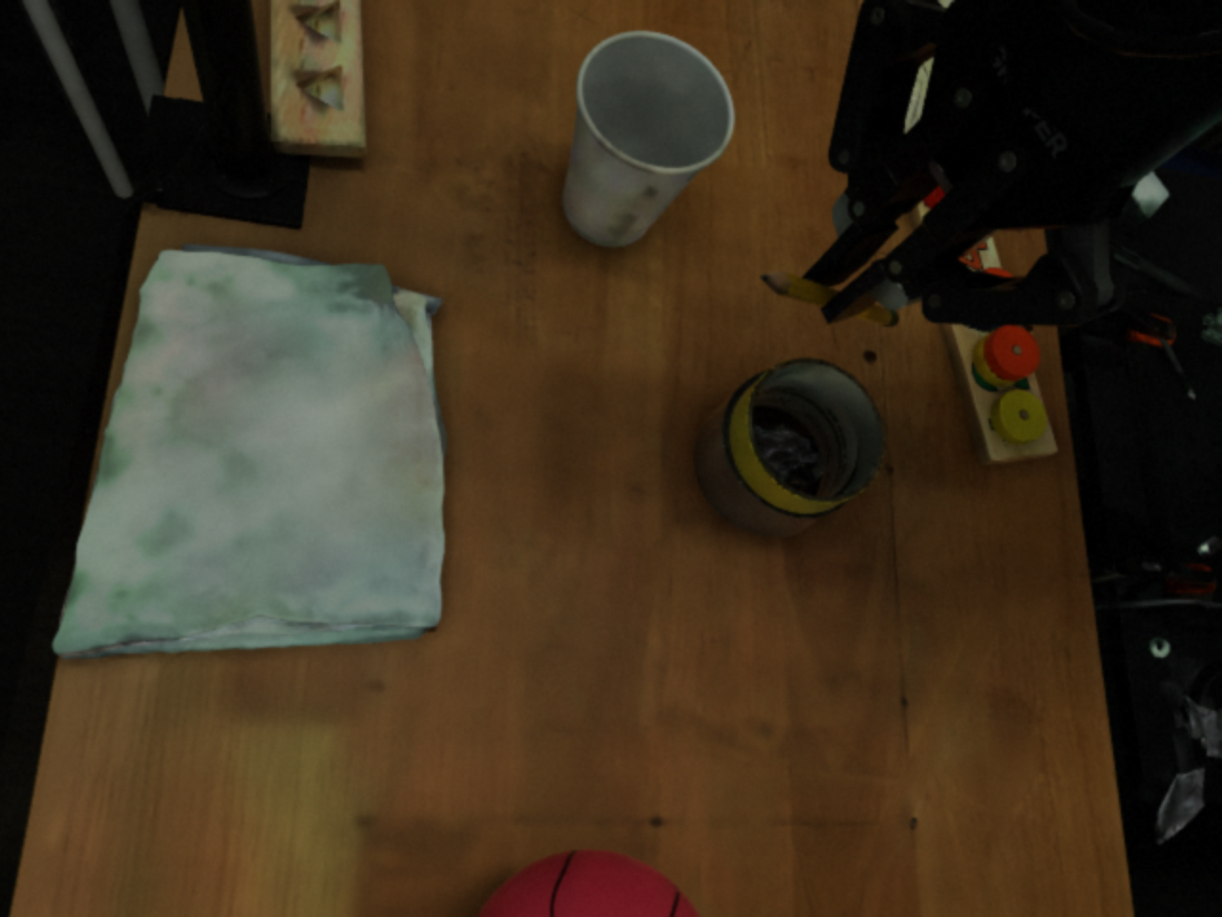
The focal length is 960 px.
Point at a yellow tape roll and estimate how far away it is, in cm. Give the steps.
Position in the image: (808, 373)
Endpoints: (754, 383), (862, 490)
Size in pixels = sqrt((862 - 754)**2 + (490 - 383)**2) = 152 px
Physical size ~ 8.2 cm
Depth = focal length * physical size / size in pixels = 960 * 8.2 / 152 = 51.8 cm
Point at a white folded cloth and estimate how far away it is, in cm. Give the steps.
Position in the image: (203, 478)
Endpoints: (245, 649), (268, 250)
Size in pixels = sqrt((268 - 245)**2 + (649 - 250)**2) = 400 px
Physical size ~ 21.5 cm
Depth = focal length * physical size / size in pixels = 960 * 21.5 / 400 = 51.6 cm
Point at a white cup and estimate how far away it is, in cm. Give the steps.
Position in the image: (659, 132)
Endpoints: (561, 199), (702, 55)
Size in pixels = sqrt((702 - 561)**2 + (199 - 55)**2) = 202 px
Physical size ~ 11.9 cm
Depth = focal length * physical size / size in pixels = 960 * 11.9 / 202 = 56.6 cm
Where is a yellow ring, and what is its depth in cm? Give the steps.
Position in the image: (1024, 432)
Endpoints: (1006, 392), (1030, 442)
Size in pixels = sqrt((1030 - 1006)**2 + (442 - 392)**2) = 55 px
Physical size ~ 3.5 cm
Depth = focal length * physical size / size in pixels = 960 * 3.5 / 55 = 61.1 cm
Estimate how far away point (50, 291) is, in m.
1.343
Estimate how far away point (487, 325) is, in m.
0.568
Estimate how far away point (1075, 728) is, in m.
0.590
